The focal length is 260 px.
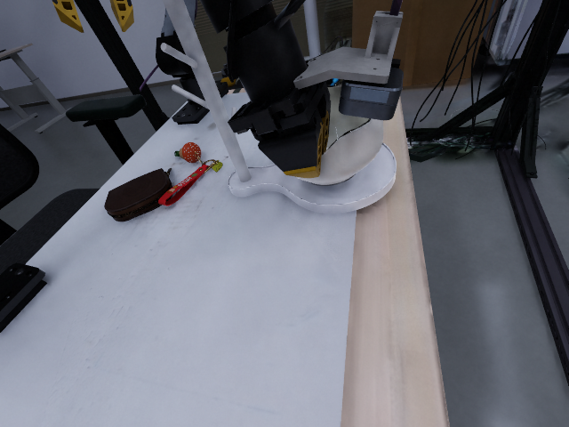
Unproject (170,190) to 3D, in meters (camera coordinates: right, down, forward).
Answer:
(-0.191, -0.038, 0.436)

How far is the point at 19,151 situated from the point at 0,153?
0.04 meters

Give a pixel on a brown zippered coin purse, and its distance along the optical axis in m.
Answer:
(147,187), 0.444 m

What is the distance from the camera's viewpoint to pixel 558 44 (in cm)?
92.6

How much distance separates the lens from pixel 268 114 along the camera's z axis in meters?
0.20

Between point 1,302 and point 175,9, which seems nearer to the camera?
point 175,9

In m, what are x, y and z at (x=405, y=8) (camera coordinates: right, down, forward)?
(0.729, -1.231, 1.563)

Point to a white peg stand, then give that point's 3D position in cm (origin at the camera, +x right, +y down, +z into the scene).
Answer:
(308, 196), at (3.3, -2.4, 36.2)

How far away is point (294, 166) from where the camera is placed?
9.96 inches

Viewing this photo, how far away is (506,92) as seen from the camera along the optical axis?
1.10m

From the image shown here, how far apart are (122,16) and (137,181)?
0.26m

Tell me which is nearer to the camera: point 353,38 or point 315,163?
point 315,163

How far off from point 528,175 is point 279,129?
1.28 meters

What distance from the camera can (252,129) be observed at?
0.24m

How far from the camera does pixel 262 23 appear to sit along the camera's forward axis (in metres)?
0.19

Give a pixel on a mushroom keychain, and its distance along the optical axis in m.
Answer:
[194,151], 0.500 m

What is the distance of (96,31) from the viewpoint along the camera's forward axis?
1.46 metres

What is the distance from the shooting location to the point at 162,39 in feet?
1.92

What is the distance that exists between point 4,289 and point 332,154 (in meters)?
0.47
